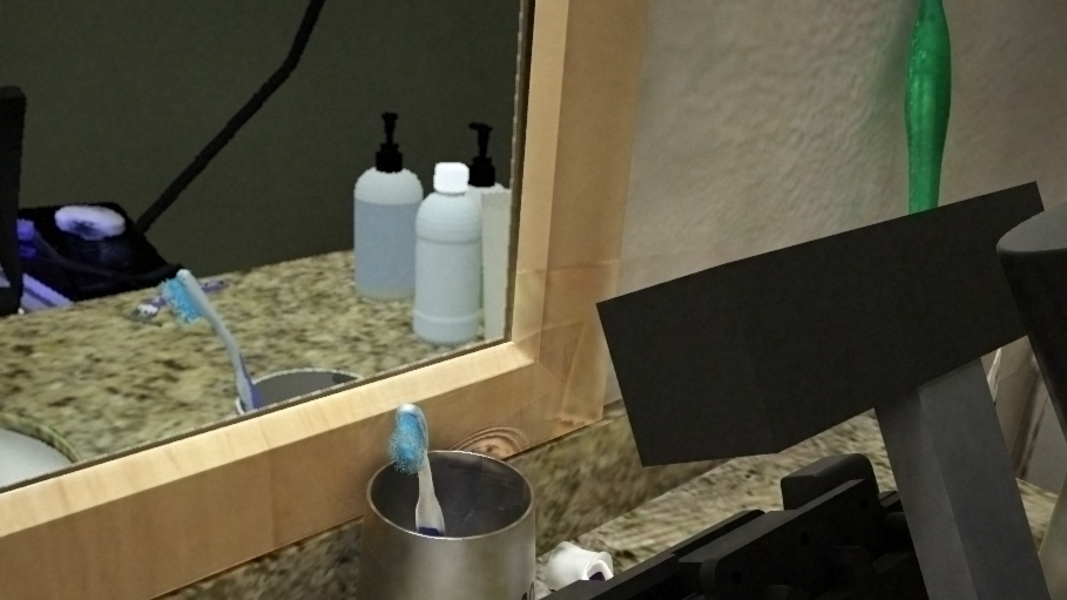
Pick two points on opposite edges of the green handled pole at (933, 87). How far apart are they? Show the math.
Physical span: about 3.2 cm
Edge pixels: (905, 86), (951, 89)
Span in the image = sqrt((951 - 905)^2 + (89 - 86)^2) = 46 px
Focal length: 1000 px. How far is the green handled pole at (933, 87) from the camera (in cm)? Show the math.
Depth = focal length * physical span / span in the image = 1000 * 3.2 / 46 = 69.6 cm
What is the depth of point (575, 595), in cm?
17.5
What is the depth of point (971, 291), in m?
0.16
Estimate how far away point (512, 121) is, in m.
0.50
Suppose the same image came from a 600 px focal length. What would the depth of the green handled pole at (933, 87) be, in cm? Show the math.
Depth = focal length * physical span / span in the image = 600 * 3.2 / 46 = 41.7 cm
